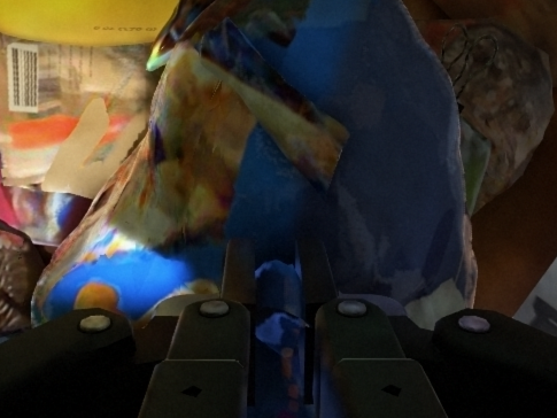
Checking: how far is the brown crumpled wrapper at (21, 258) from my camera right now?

About 26.4 centimeters

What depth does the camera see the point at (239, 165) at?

About 16.2 centimeters

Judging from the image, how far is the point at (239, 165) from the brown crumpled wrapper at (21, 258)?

About 14.5 centimeters

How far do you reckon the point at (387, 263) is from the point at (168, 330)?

About 7.3 centimeters

